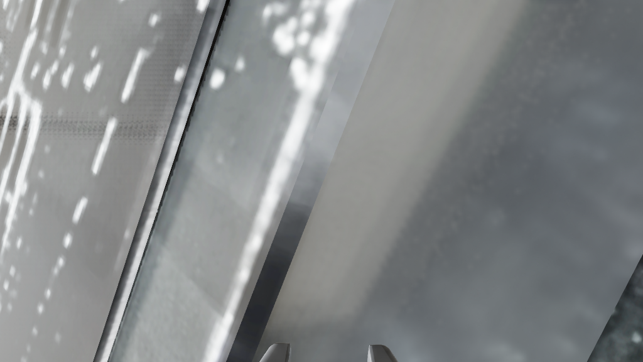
Pixel <554, 281> is at a depth of 0.221 m.
Pixel <394, 130> has a depth from the camera of 0.115 m.
The z-distance from the camera to pixel <561, 288> is 0.231 m.
Seen from the camera, pixel <352, 204> lies at a depth of 0.116 m.
Given pixel <556, 67> and pixel <198, 281>, the farther one from the lens is pixel <556, 67>.
The camera is separated from pixel <341, 54> by 0.103 m.
The distance from pixel <394, 130> to pixel <554, 281> is 0.132 m.
A string stretched from pixel <198, 281> to pixel <341, 54> would measure 0.050 m.
